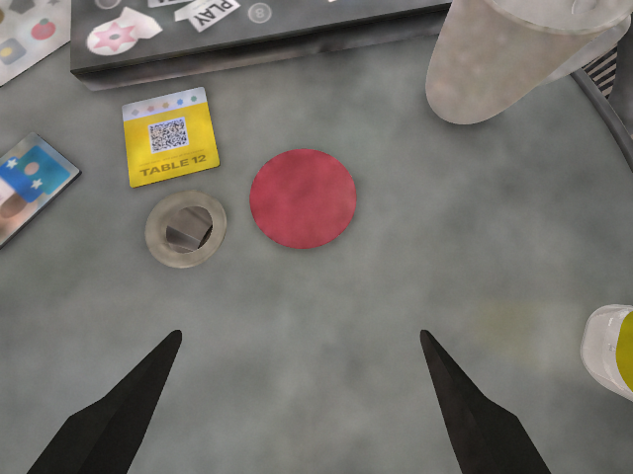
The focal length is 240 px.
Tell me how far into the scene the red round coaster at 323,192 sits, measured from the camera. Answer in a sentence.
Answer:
The camera is separated from the red round coaster at 323,192 by 205 millimetres.
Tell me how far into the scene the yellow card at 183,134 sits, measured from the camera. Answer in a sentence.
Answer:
The camera is separated from the yellow card at 183,134 by 221 millimetres.
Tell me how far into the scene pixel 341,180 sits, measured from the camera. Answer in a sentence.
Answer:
The camera is separated from pixel 341,180 by 208 millimetres.
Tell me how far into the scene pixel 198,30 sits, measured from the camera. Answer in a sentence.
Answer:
The camera is separated from pixel 198,30 by 220 millimetres.
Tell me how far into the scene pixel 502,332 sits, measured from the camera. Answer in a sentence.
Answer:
The camera is separated from pixel 502,332 by 180 millimetres.
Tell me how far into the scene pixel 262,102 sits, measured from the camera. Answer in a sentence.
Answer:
The camera is separated from pixel 262,102 by 231 millimetres.
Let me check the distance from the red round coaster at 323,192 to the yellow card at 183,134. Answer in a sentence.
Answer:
The actual distance between the red round coaster at 323,192 and the yellow card at 183,134 is close to 143 millimetres.
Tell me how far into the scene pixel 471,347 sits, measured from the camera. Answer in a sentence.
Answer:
The image puts pixel 471,347 at a depth of 178 millimetres.
